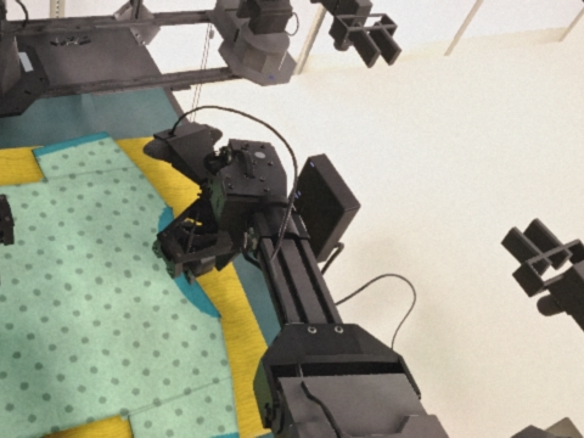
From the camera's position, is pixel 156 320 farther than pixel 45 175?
No

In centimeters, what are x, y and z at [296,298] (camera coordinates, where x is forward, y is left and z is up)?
(46.5, -0.3, -5.9)

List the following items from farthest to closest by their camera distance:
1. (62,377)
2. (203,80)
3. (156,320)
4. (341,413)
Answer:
1. (203,80)
2. (156,320)
3. (62,377)
4. (341,413)

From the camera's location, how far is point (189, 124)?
0.724 m

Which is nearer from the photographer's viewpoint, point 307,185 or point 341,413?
point 341,413

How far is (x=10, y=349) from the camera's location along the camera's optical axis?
66.3 cm

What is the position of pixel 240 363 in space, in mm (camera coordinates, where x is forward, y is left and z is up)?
(755, 62, -174)

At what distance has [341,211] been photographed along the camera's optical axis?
790 mm

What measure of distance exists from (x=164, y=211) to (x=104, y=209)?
81mm

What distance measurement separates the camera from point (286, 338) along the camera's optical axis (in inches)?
16.29

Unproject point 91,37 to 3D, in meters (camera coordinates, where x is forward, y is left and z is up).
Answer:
(1.177, 0.378, 0.344)

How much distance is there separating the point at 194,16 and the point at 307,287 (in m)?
0.962

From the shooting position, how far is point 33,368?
0.660 metres

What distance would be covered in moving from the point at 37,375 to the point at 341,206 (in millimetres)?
400

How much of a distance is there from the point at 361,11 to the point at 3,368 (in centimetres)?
72.3

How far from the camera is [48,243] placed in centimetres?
76.2

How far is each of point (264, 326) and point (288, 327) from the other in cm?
49.5

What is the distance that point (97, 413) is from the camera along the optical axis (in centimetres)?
65.9

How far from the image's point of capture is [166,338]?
0.738 meters

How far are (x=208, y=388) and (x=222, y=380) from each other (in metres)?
0.020

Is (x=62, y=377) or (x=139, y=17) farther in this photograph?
(x=139, y=17)

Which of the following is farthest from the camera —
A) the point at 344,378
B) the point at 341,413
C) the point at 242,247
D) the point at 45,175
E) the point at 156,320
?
the point at 45,175

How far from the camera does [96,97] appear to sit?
3.540ft
